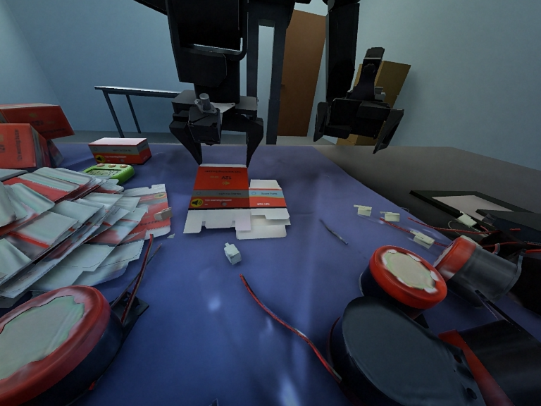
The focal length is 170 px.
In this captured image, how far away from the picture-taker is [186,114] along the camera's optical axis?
0.235m

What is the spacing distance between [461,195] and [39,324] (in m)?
0.571

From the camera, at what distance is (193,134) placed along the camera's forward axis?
0.158 meters

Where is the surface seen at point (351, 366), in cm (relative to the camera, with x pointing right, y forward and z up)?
(4.5, 9.4, -9.1)

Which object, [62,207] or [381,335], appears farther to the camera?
[62,207]

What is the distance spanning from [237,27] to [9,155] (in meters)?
0.358

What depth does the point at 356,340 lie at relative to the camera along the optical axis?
97mm

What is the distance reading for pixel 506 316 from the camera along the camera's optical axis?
99 millimetres

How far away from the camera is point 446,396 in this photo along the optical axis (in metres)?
0.081

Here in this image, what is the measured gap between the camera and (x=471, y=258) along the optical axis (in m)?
0.148

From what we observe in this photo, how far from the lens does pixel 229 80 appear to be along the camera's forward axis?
0.642 ft

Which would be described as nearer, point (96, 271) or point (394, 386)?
point (394, 386)

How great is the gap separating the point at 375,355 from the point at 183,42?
11.90 inches

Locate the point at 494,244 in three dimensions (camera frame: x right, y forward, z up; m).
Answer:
(0.271, 0.205, -0.051)

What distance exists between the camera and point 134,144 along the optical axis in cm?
33.2

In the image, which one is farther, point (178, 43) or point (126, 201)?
point (126, 201)
